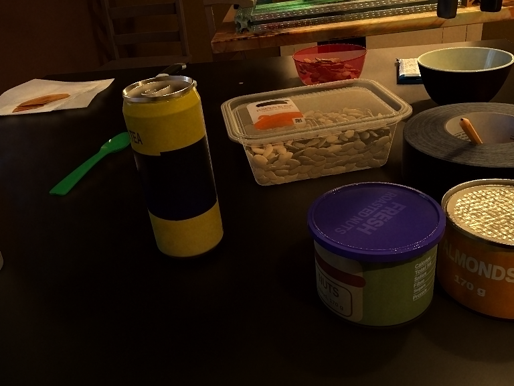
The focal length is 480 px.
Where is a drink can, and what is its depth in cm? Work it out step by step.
Position in the image: (170, 164)
Edges: (154, 77), (200, 256)
Size in pixels = sqrt((200 - 154)^2 + (256 - 77)^2) = 185 px
True size: about 14.9 cm
Depth = focal length * true size / size in pixels = 480 * 14.9 / 185 = 38.7 cm
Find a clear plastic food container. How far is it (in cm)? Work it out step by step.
Position in the image: (324, 125)
Edges: (238, 143), (411, 114)
Size in pixels = sqrt((411 - 238)^2 + (143 - 114)^2) = 175 px
True size: about 17.2 cm
Depth = focal length * true size / size in pixels = 480 * 17.2 / 175 = 47.2 cm
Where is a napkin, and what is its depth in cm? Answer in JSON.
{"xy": [47, 87], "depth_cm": 95.5}
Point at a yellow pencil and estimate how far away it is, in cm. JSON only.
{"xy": [470, 129], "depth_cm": 37.4}
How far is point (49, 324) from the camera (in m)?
0.358
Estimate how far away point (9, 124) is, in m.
0.791
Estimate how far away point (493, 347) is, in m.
0.296
